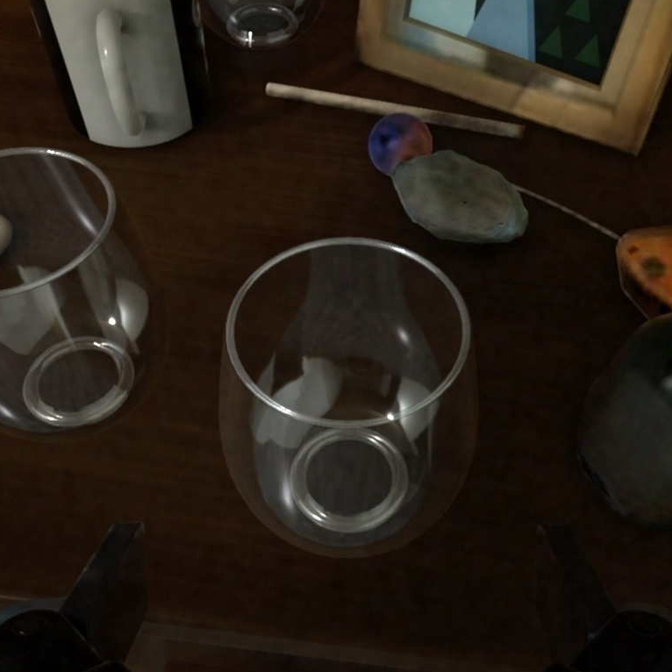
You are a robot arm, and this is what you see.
**The point at (471,74) is less than 20 centimeters from camera, true?
[A] Yes [B] No**
B

**Between the pale stick at (359,104) and the stemless glass at (305,417), which is nearer the lens?
[A] the pale stick [B] the stemless glass**
B

**I want the one farther from the camera, the grey stone at (466,184) or the point at (618,57).
[A] the grey stone at (466,184) [B] the point at (618,57)**
B

**How far apart, point to point, are the point at (541,535) and the stemless glass at (305,417)?
[A] 6.7 centimeters [B] 12.2 centimeters**
A

**Straight-line distance, the pale stick at (359,104) to the grey stone at (466,184)?
[A] 12.6 centimeters [B] 22.3 centimeters [C] 7.1 centimeters**
A

**Length of the straight line joining the point at (70,79) and the point at (471,74)?
[A] 20.9 centimeters [B] 32.0 centimeters**
A

